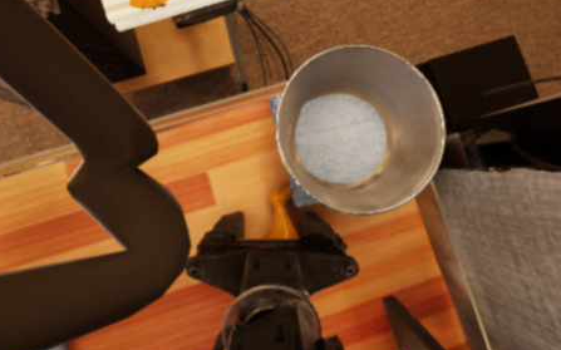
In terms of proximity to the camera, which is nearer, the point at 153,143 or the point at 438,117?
the point at 153,143

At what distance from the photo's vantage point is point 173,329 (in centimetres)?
20.6

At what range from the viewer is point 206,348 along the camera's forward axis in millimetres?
208

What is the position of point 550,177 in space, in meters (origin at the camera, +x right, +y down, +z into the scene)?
(0.160, -0.001, 0.150)

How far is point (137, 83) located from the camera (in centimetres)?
53.4

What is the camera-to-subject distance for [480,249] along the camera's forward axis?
0.221 metres

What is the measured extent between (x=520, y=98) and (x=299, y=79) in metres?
0.451

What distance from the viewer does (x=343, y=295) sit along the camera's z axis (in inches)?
8.55

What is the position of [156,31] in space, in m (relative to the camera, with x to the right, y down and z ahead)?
(-0.305, -0.355, 0.535)

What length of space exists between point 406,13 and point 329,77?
82.9cm

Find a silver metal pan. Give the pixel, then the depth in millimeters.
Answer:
(388, 190), 183 millimeters

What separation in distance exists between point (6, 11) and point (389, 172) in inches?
8.34

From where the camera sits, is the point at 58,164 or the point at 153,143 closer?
the point at 153,143

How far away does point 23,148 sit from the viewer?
67.2 centimetres

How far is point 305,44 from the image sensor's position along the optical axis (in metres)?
0.736

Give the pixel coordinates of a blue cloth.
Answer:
(323, 137)

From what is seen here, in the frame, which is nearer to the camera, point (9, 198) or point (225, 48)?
point (9, 198)

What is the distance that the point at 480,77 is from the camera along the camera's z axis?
1.291 feet

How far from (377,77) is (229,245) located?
0.547ft
